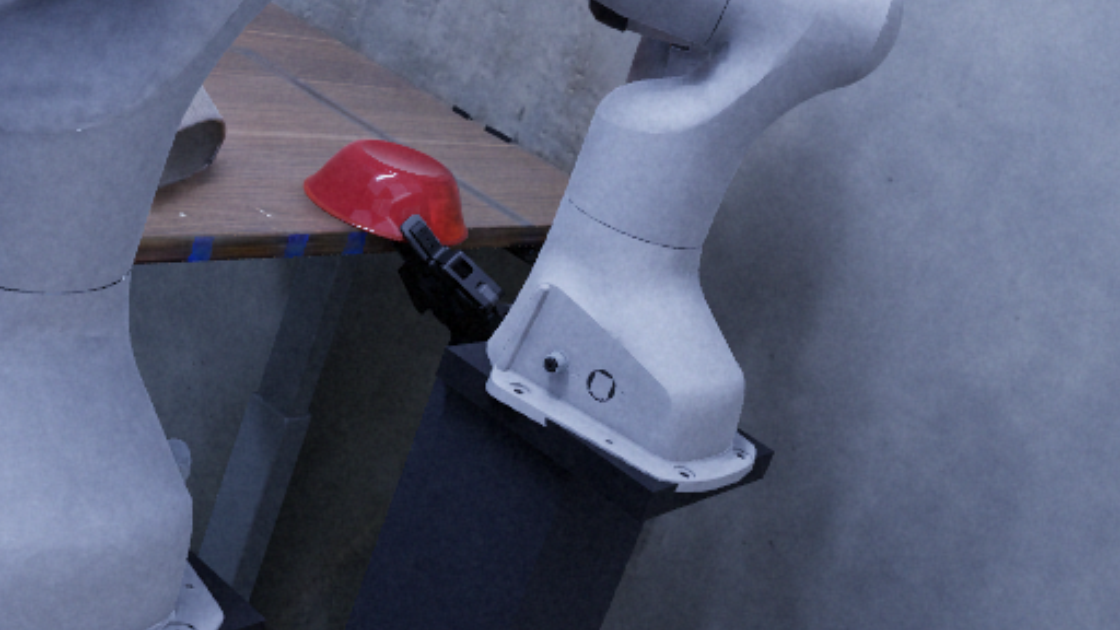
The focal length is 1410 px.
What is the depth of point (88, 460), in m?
0.596
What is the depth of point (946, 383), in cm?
144.5
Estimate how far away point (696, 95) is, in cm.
98.7
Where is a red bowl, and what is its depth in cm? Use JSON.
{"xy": [366, 171], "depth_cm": 128.1}
